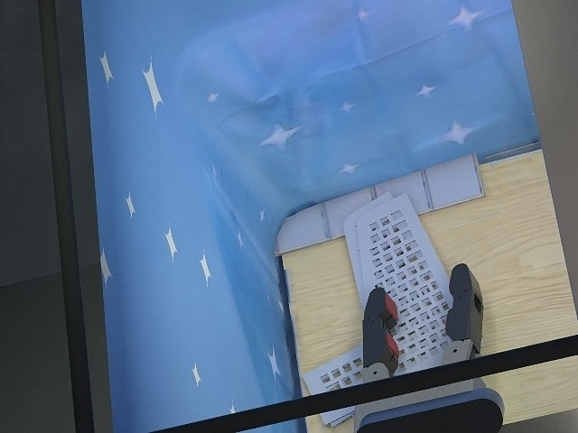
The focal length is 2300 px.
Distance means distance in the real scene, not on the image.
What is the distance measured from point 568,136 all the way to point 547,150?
26 millimetres

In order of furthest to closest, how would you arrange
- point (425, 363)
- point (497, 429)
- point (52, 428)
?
point (52, 428), point (425, 363), point (497, 429)

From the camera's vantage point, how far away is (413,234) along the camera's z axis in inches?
131.80

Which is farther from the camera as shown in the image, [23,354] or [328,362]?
[23,354]

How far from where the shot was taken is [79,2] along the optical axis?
3.598 metres

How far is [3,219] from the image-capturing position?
4167mm

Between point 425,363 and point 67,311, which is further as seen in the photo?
point 425,363

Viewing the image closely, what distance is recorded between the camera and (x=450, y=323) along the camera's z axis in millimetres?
3158

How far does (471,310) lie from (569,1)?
78.1 centimetres

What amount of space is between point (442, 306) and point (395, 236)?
0.441 ft

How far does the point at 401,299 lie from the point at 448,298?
2.73 inches

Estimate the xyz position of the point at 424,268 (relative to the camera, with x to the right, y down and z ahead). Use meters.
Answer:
(0.196, 0.075, 3.323)

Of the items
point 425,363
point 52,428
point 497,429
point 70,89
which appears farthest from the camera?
point 52,428

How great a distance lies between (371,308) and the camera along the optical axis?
3.254 metres

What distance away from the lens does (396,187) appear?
3398mm

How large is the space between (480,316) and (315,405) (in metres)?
0.904

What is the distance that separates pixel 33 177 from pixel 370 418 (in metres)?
1.768

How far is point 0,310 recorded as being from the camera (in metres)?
4.367

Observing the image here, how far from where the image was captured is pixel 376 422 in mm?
2366

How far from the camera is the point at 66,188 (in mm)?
2512

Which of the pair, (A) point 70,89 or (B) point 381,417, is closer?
(B) point 381,417

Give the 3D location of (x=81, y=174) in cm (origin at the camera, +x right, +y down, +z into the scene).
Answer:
(-36.6, -7.4, 406.2)

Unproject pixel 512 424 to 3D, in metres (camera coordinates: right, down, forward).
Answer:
(0.245, 0.228, 2.516)
